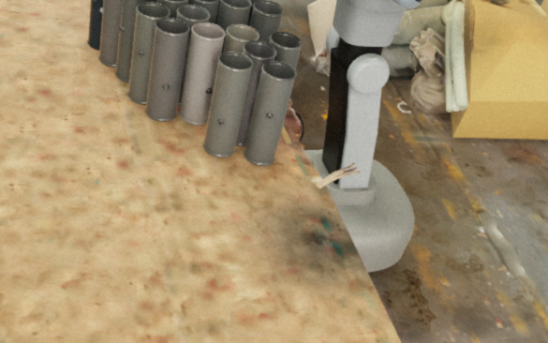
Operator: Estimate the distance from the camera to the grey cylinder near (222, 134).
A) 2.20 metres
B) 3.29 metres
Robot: A) 2.20 metres
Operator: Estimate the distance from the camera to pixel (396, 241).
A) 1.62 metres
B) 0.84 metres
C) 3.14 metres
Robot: C) 3.14 metres
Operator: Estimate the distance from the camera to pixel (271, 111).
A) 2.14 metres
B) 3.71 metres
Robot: A) 2.14 metres
